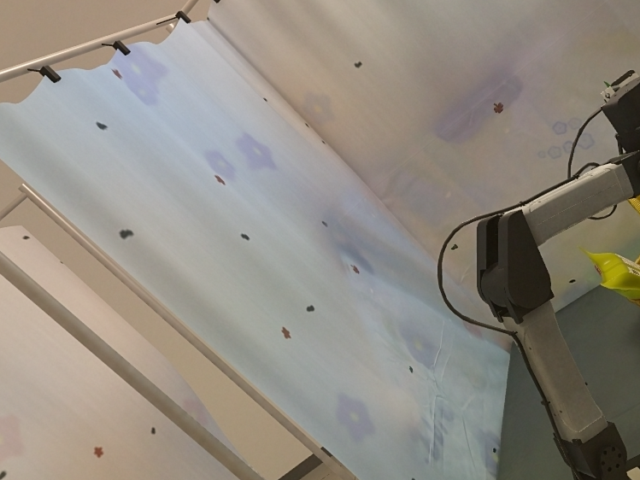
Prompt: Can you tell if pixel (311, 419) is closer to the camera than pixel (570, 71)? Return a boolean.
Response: true

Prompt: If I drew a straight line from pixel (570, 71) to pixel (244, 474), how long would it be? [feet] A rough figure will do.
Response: 3 ft

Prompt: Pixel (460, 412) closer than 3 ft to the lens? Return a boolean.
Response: false

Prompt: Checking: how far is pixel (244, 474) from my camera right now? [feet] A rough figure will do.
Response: 3 ft

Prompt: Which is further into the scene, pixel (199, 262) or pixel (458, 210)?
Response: pixel (458, 210)

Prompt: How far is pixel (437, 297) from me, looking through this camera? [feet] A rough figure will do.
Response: 5 ft

